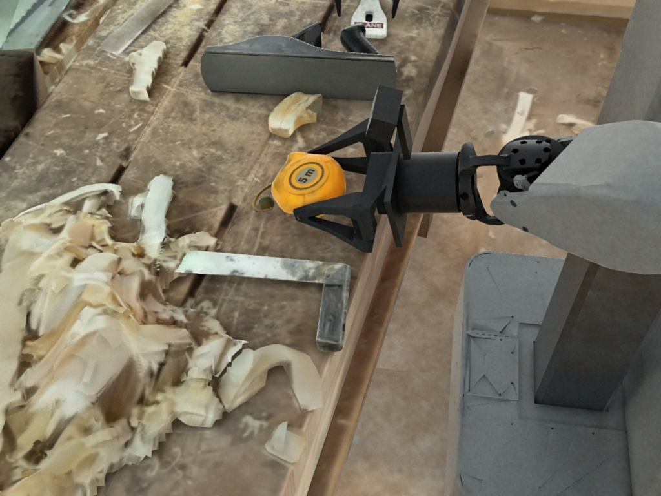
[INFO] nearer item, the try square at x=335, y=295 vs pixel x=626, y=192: Pixel x=626, y=192
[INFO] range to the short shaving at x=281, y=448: 70.5 centimetres
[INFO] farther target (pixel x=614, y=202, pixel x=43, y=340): Pixel x=43, y=340
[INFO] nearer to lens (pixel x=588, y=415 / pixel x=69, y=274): Pixel x=69, y=274
